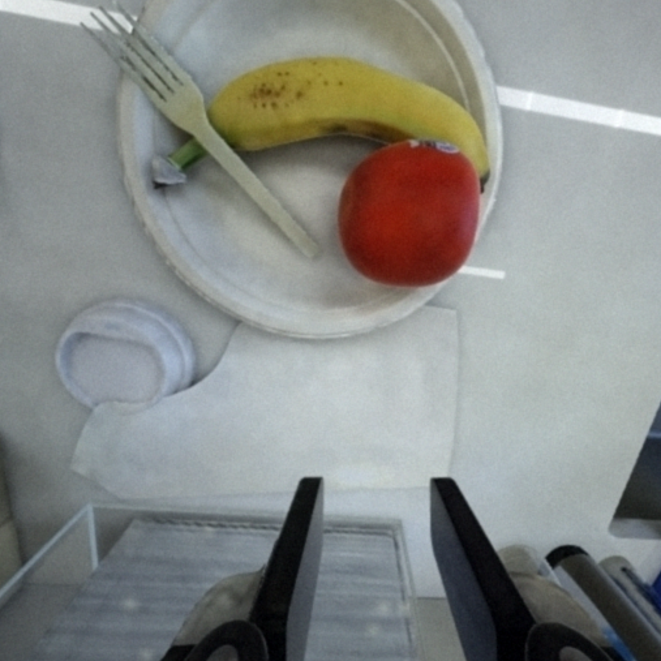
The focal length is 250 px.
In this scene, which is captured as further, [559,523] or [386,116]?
[559,523]

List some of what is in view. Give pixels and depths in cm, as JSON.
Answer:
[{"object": "beige plastic fork", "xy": [185, 108], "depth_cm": 13.2}, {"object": "red apple", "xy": [412, 223], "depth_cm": 9.5}, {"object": "yellow banana", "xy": [396, 116], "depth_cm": 10.9}, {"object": "small cup lid", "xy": [159, 353], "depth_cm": 19.1}]

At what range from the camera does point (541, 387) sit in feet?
0.642

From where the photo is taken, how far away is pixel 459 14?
0.099m

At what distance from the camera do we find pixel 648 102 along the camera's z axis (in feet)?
0.377

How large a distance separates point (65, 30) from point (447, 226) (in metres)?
0.251

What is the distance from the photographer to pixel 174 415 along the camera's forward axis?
0.219 meters

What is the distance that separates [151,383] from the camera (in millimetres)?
204

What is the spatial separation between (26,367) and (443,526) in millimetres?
299

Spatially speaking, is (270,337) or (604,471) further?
(604,471)

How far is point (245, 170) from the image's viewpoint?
13.9cm

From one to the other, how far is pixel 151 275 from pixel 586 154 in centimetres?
32.1

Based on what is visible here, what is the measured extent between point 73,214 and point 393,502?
33.9cm

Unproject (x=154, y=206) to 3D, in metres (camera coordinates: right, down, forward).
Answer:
(-0.100, -0.079, 0.151)

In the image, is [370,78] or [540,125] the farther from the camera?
[540,125]

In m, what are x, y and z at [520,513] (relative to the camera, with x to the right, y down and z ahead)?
(0.191, 0.168, 0.243)

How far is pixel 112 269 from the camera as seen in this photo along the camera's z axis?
19.1cm

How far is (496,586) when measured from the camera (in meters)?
0.049
